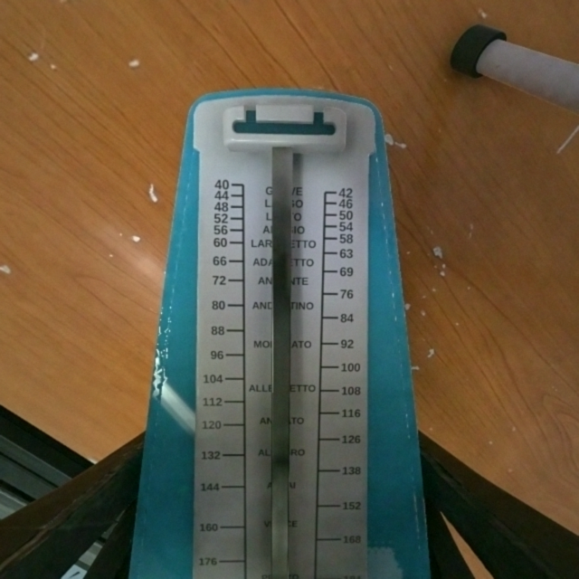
Do we move right or left to line up with the white music stand at <485, 51>? Reply in plain English.
Horizontally, the white music stand at <485, 51> is offset from the gripper to the right.

If the end effector travels 0.06 m straight along where it's pointed, does it stop short of the white music stand at <485, 51>? Return a boolean.
True

As viewed from the wrist camera, by how much is the white music stand at <485, 51> above or below the gripper's line, in meters? Reply in plain English.
In the tool frame, the up-or-down offset from the tool line to the white music stand at <485, 51> is 0.162 m up.

